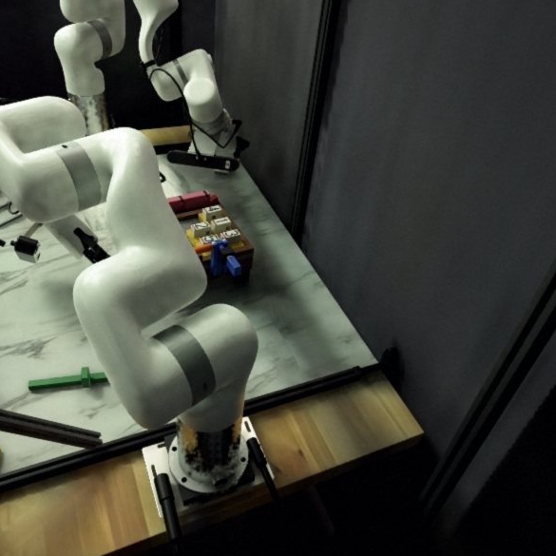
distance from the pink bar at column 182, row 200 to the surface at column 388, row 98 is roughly 52.5 centimetres
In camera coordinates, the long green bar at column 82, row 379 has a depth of 94.3 centimetres.
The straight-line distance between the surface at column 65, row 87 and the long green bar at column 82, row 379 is 104.9 centimetres.
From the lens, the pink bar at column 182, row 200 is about 123.5 centimetres away.
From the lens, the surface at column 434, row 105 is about 82.7 centimetres away.
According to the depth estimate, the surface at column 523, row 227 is 71.4 centimetres from the camera.
